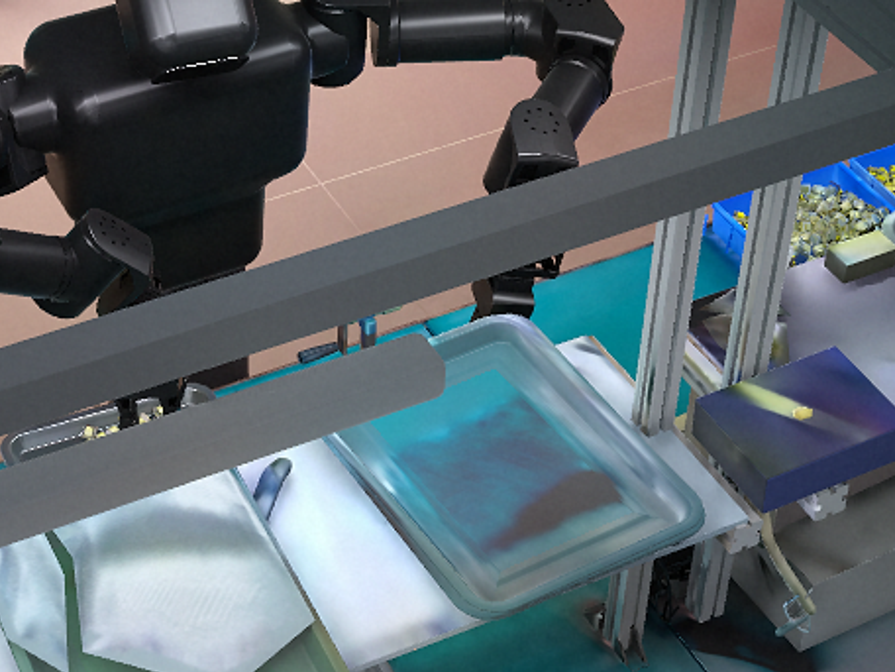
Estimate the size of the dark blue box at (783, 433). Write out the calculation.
Actual size ≈ 19.3 cm
Edge pixels: (715, 461), (883, 394)
Size in the image = √((883 - 715)² + (461 - 394)²) = 181 px
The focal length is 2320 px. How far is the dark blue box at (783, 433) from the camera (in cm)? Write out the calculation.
Depth = focal length × actual size / size in the image = 2320 × 19.3 / 181 = 247.4 cm
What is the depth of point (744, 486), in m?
2.44
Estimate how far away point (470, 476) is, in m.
2.44
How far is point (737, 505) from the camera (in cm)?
243.3
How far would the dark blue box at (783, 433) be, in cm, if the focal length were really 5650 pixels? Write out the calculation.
Depth = focal length × actual size / size in the image = 5650 × 19.3 / 181 = 602.5 cm
